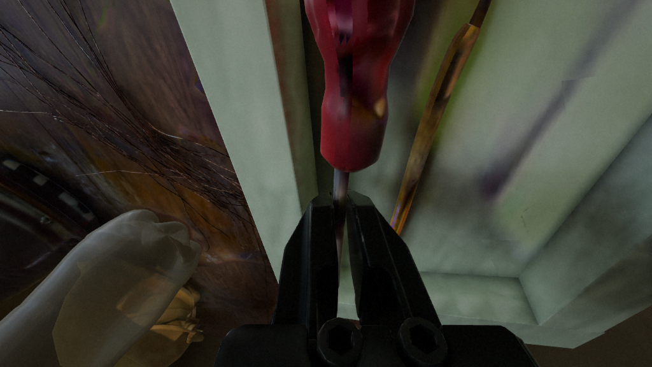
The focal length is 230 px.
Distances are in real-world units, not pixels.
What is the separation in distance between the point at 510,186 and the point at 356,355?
12.7 cm

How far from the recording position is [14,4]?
0.154 metres

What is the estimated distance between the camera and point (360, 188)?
0.447ft

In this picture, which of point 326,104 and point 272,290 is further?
point 272,290

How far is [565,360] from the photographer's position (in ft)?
3.617

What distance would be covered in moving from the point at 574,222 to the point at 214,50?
6.86 inches

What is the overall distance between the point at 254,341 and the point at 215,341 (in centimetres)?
142.1

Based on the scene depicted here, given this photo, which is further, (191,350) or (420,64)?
(191,350)

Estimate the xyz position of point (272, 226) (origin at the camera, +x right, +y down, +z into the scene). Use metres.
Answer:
(-0.029, 0.023, 0.127)

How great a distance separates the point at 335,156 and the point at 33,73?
0.278 m

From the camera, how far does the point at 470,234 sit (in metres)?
0.142

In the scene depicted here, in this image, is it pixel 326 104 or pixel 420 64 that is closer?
pixel 326 104

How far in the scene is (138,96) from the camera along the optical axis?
7.18 inches

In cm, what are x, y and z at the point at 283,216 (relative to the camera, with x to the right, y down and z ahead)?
(-2.2, 1.7, 11.9)

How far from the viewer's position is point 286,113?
8.2 centimetres

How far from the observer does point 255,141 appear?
9.1 cm

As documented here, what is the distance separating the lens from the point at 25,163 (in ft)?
0.917
